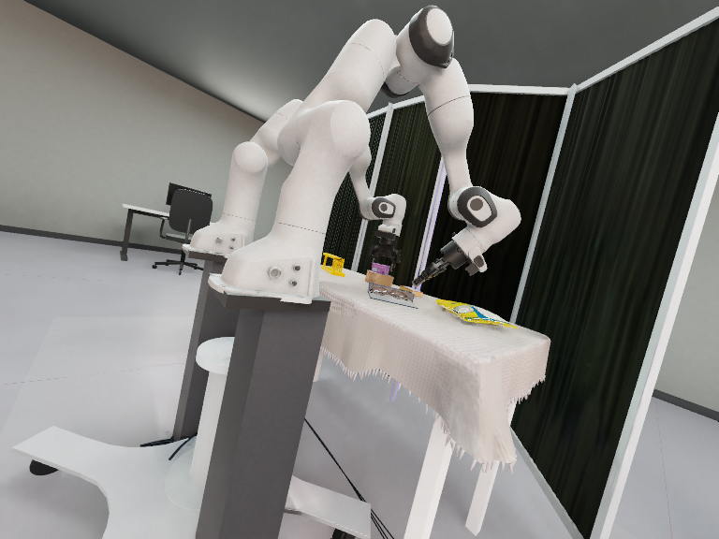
Which is the more faraway one, the point at (313, 310) or the yellow food bag seen at (468, 311)? Reply in plain English.
The yellow food bag seen at (468, 311) is deeper.
I'm checking: the open tray seen at (388, 288) further than 60 cm from the camera?
Yes
What's the length of the vector from the yellow food bag seen at (468, 311) to the open tray seen at (388, 288), in centimetres? Reply in plain English.
That's roughly 27.8 cm.
Which is at less depth: the point at (185, 426) or the point at (223, 526)? Reply in plain English.
Should be the point at (223, 526).
